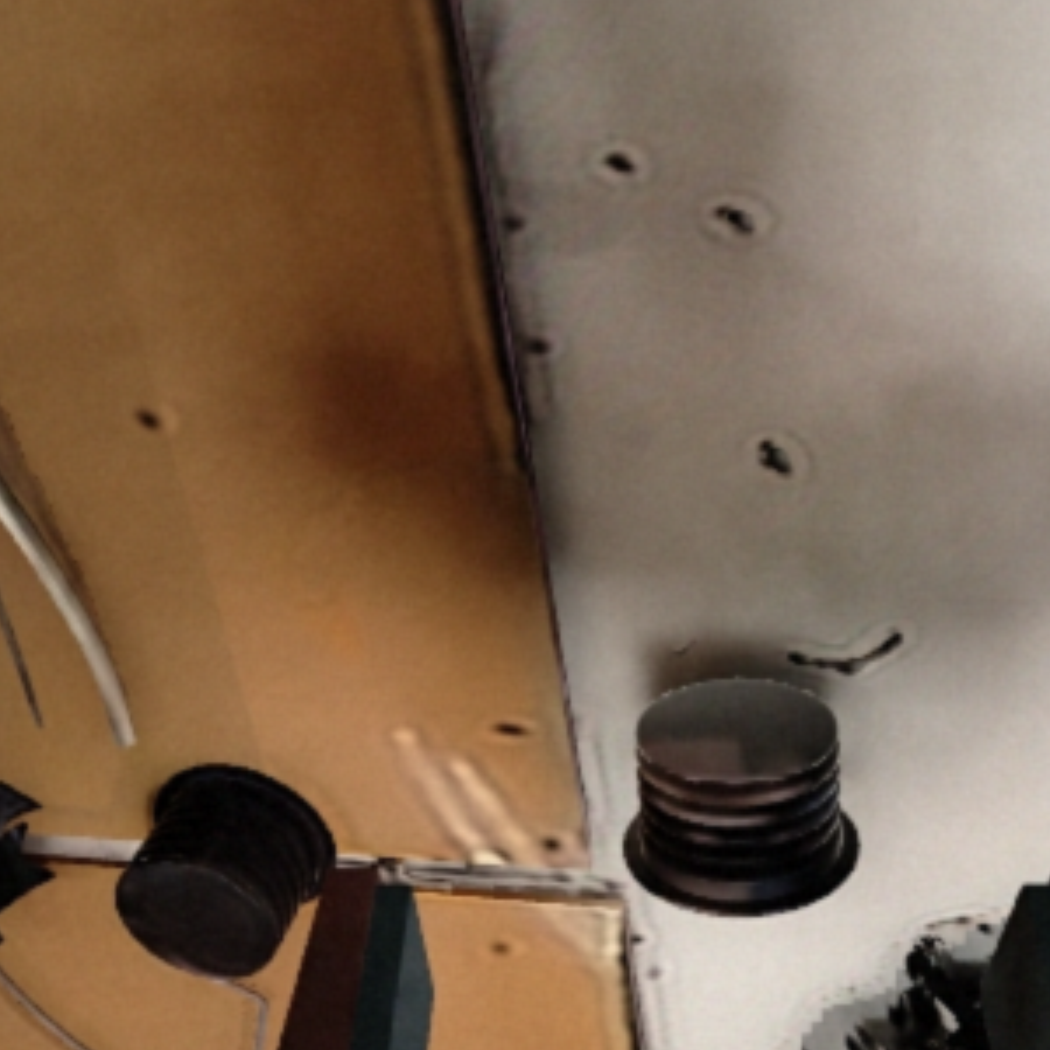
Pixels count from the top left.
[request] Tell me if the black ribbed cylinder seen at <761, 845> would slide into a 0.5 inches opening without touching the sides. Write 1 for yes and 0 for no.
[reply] 0
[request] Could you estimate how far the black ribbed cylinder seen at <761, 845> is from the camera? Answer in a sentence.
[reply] The image puts the black ribbed cylinder seen at <761, 845> at a depth of 7.3 inches.
